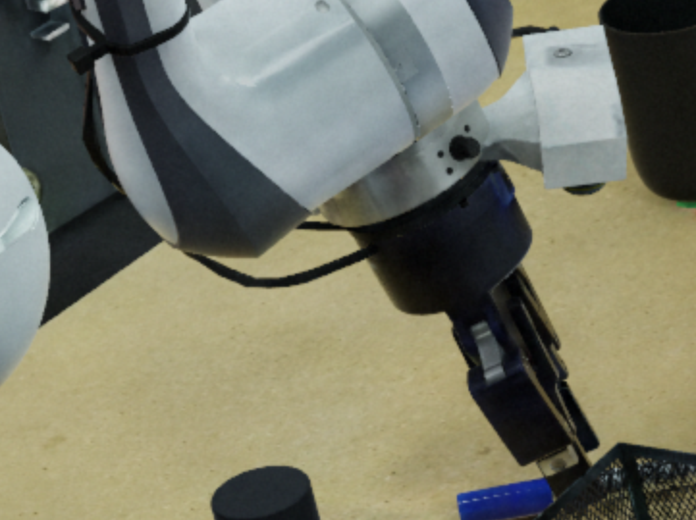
Q1. Are the camera and the point at <240, 262> more than 4 m apart? (yes/no)
A1. no

Q2. how far away is the point at <471, 235> from the point at <162, 330>
A2. approx. 0.4 m

Q3. Distance from the point at <240, 262> to the point at <405, 26>?
A3. approx. 0.6 m

Q4. Camera-to-point at <405, 26> range?
A4. approx. 1.7 m

Q5. Guess how far the point at <427, 8> is from the lens.
A5. approx. 1.7 m

Q6. 5 m: is the point at <162, 330> farther than that from the camera? (yes/no)
A6. no

Q7. How far does the camera sit from the point at <673, 372>?
A7. approx. 2.0 m

Q8. What's the z-distance of the point at <654, 251> from the camera?
A8. approx. 2.2 m

